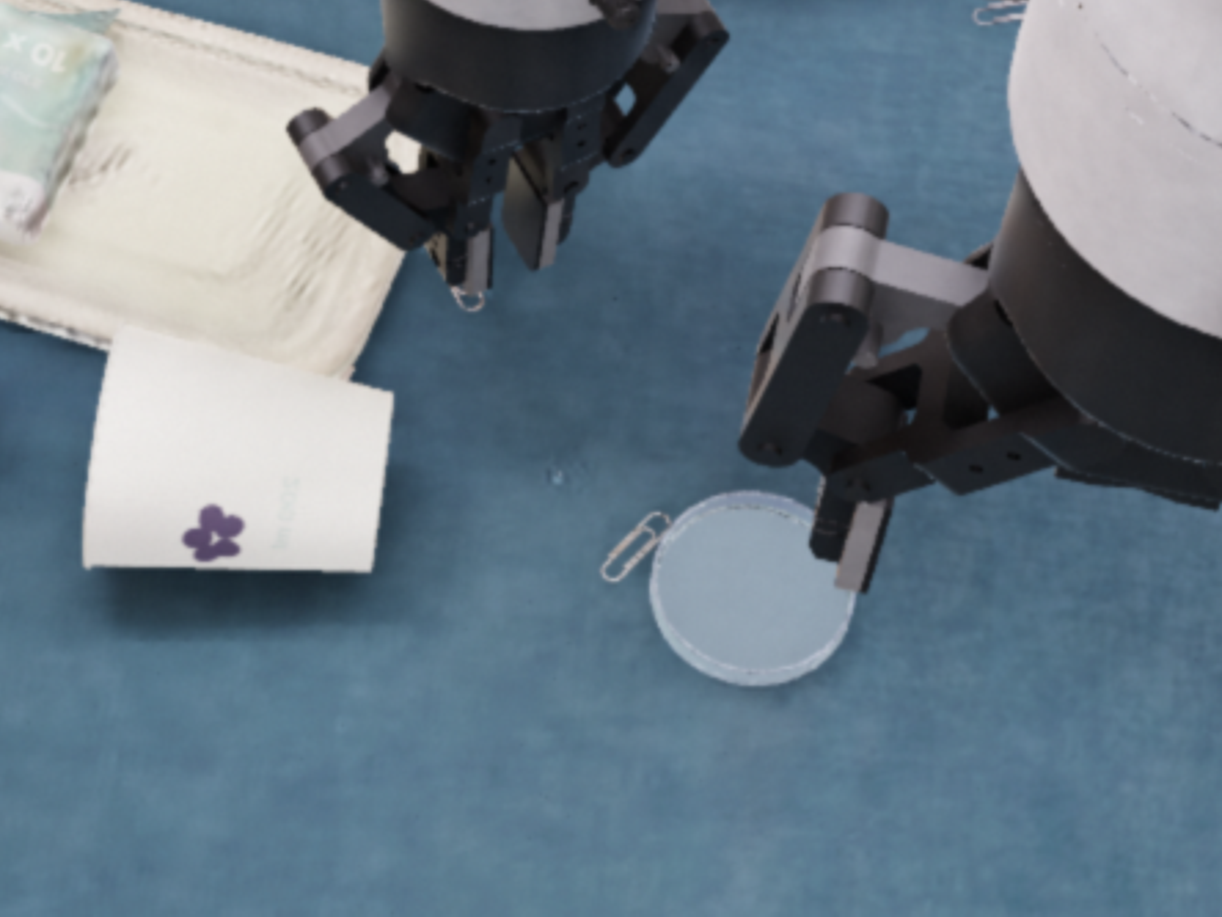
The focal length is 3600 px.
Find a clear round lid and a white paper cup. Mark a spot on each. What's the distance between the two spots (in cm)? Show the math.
Clear round lid: pixel (772, 631), depth: about 105.8 cm
White paper cup: pixel (284, 444), depth: about 101.4 cm
Gap in the image plane: about 14.9 cm
Depth gap = 105.8 - 101.4 = 4.4 cm
Straight-line distance = sqrt(gap in the image plane^2 + depth gap^2) = sqrt(14.9^2 + 4.4^2) = 15.5 cm
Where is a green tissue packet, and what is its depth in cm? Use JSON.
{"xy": [4, 111], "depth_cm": 110.3}
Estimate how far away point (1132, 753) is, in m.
1.051
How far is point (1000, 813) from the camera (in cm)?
103.6
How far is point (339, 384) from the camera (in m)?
1.036
